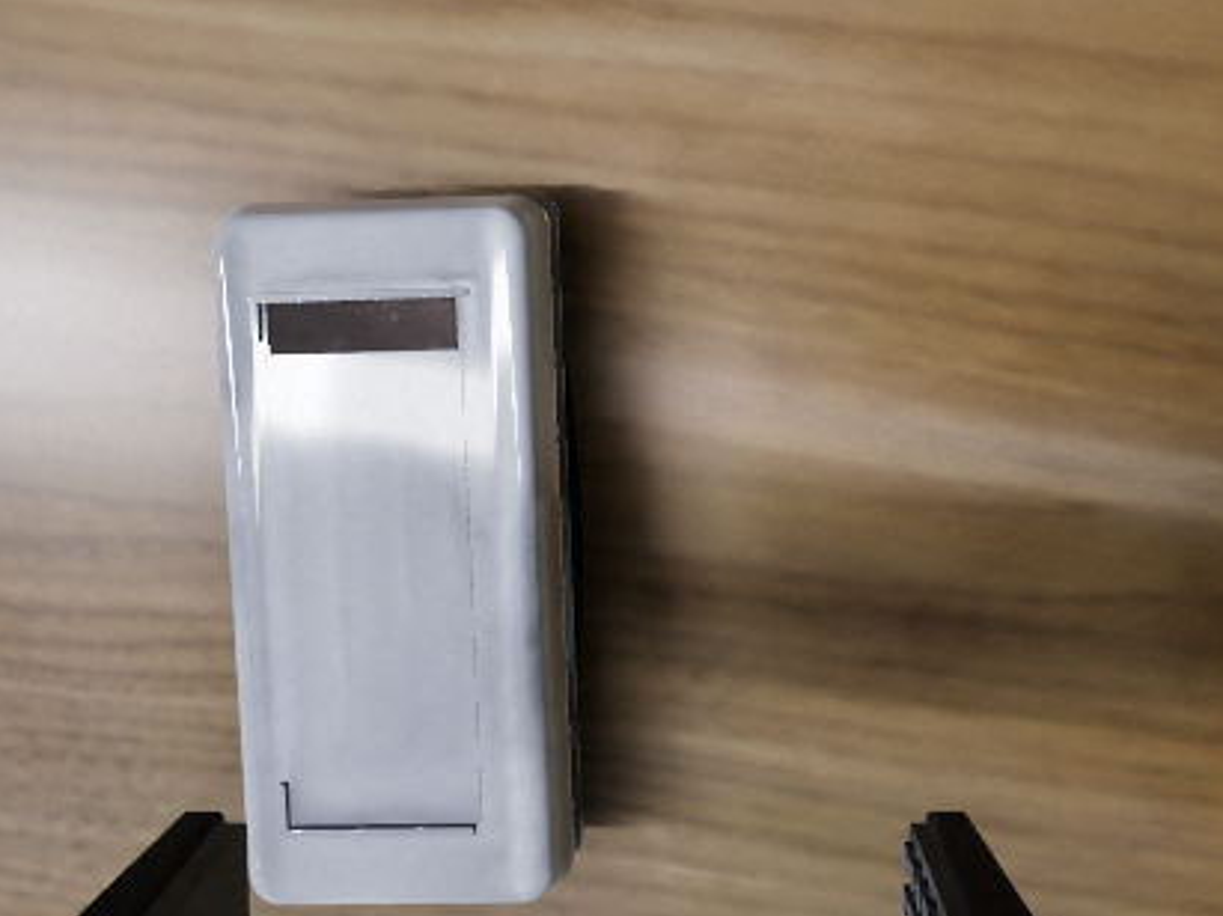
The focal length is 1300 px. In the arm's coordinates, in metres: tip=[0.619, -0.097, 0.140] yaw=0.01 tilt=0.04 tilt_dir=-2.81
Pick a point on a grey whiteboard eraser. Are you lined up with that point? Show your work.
Grey whiteboard eraser: pixel (334, 307)
Spot straight below the gripper: (632, 654)
Error right in the picture ≈ -0.042 m
Error up in the picture ≈ 0.063 m
Picture right, in the arm's axes = (cos(yaw), sin(yaw)) = (cos(0.01), sin(0.01)) = (1.000, 0.010)
Picture up, in the arm's axes = (-sin(yaw), cos(yaw)) = (-0.010, 1.000)
Move = error right · picture right + error up · picture up = -0.042 · (1.000, 0.010) + 0.063 · (-0.010, 1.000) = (-0.043, 0.063) m
New position = tip + move = (0.619, -0.097) + (-0.043, 0.063) = (0.576, -0.034) m
Length of the move = √((-0.043)² + 0.063²) = 0.076 m
Lined up (within 0.02 m)? 0.076 ≥ 0.02, so no
